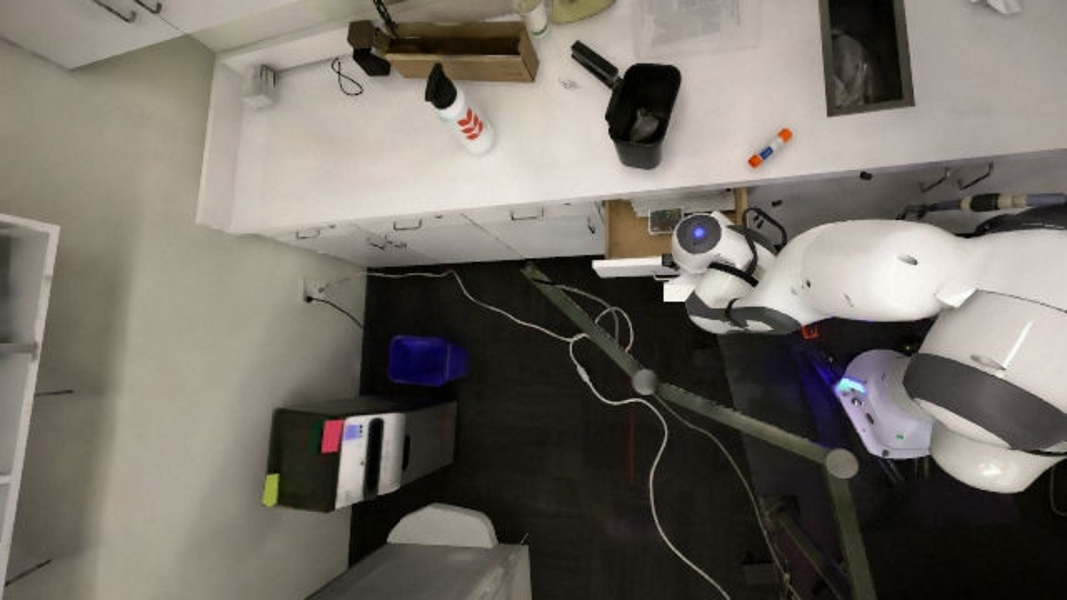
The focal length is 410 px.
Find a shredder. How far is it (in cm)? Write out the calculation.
Location: (324, 465)
Edges: (268, 454), (453, 454)
Size in pixels = 453 − 268 = 185 px
Physical size ≈ 74.0 cm
Depth = focal length × physical size / size in pixels = 410 × 74.0 / 185 = 164.0 cm
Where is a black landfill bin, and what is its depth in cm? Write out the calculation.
Location: (642, 85)
Edges: (607, 108), (673, 120)
Size in pixels = √((673 − 607)² + (120 − 108)²) = 67 px
Physical size ≈ 15.0 cm
Depth = focal length × physical size / size in pixels = 410 × 15.0 / 67 = 91.8 cm
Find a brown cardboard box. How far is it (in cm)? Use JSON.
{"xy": [410, 59], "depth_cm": 121.0}
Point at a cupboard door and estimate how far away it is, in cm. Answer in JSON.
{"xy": [490, 249], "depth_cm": 178.2}
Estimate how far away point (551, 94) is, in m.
1.18
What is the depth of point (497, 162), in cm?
120.1
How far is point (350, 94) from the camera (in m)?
1.39
